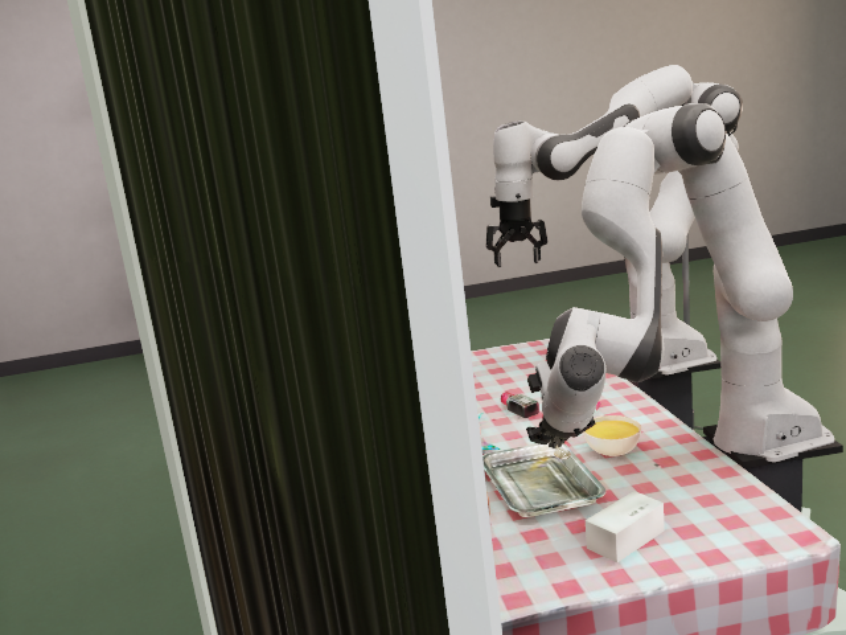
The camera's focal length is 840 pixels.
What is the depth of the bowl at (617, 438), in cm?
164.9
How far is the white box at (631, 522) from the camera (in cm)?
142.9
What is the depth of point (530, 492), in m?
1.602
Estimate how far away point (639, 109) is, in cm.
192.2
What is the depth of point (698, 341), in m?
2.112
